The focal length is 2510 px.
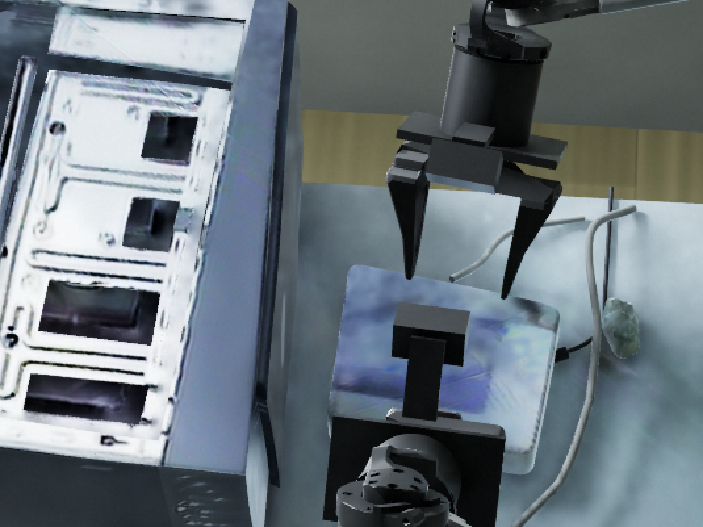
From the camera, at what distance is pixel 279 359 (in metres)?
1.579

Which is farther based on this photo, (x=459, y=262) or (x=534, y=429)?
(x=459, y=262)

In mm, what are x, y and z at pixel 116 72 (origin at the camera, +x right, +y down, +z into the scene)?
(-164, -133, 1745)

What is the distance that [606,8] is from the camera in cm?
154.1

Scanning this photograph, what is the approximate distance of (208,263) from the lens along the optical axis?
60.65 inches

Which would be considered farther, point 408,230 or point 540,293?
point 540,293

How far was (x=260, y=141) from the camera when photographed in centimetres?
158.8

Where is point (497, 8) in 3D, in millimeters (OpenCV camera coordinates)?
(93, -163, 1614)

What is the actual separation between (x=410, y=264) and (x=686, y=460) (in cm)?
22.3

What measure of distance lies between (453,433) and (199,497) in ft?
0.526

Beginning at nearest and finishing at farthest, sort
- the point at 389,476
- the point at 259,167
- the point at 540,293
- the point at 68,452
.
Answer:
the point at 389,476
the point at 68,452
the point at 259,167
the point at 540,293

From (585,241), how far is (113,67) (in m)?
0.348

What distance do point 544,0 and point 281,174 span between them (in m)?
0.197

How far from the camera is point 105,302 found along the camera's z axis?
5.124ft

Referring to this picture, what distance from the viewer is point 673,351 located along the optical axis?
168.4 cm

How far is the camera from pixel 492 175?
1499 mm

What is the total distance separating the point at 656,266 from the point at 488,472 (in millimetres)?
305

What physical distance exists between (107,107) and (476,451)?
348 mm

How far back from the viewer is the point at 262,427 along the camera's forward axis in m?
1.558

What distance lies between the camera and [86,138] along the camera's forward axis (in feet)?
5.277

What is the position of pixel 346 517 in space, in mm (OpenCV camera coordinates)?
(-3, 136, 1339)

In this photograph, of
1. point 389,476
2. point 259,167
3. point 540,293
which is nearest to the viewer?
point 389,476

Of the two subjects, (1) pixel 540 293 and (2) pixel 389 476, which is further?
(1) pixel 540 293
